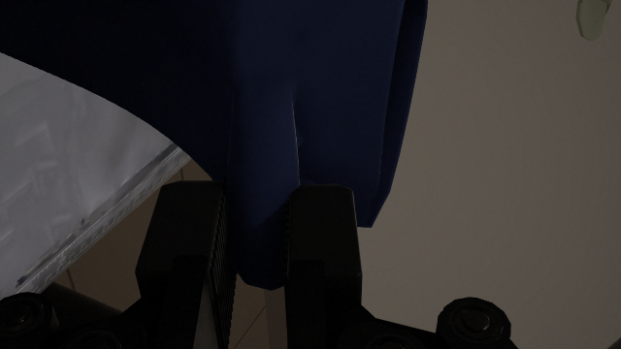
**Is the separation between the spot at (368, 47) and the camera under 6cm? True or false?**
False

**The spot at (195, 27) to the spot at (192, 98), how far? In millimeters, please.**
12mm

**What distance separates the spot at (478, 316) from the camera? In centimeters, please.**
7.2cm

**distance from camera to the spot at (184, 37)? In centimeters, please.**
10.1cm

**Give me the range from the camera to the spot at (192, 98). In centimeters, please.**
10.5cm

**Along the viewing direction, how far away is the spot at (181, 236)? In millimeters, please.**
83mm

